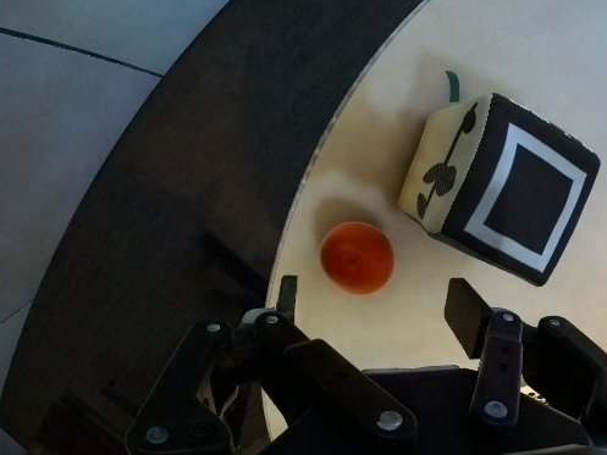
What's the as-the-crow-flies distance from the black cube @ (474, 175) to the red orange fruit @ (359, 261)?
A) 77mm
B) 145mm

A) 77mm

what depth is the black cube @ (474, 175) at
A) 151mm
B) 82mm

A) 151mm

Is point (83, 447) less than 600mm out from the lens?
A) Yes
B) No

A) Yes

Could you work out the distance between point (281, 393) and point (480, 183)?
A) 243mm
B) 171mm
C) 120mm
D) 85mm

C) 120mm

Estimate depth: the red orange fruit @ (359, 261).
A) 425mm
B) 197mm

B) 197mm

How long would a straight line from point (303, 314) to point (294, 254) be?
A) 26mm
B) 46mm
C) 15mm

B) 46mm

